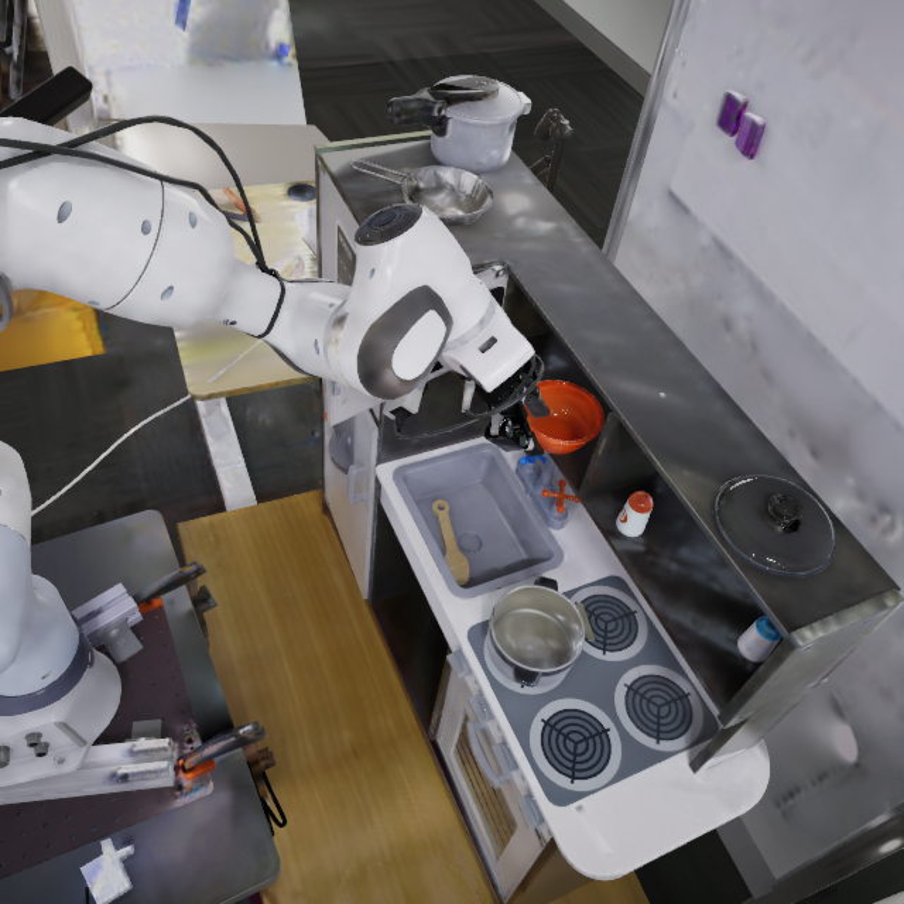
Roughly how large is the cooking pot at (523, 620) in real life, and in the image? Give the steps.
Physical size ≈ 12.9 cm
Edges: (504, 594), (564, 675)
Apparent size = √((564 - 504)² + (675 - 594)²) = 101 px
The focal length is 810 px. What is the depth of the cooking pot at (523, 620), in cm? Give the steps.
Distance = focal length × physical size / apparent size = 810 × 12.9 / 101 = 103.5 cm
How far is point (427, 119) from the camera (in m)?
1.11
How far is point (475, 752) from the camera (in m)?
1.12
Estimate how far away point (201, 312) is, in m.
0.61
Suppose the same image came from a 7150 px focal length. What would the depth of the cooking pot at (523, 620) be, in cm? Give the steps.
Distance = focal length × physical size / apparent size = 7150 × 12.9 / 101 = 913.2 cm
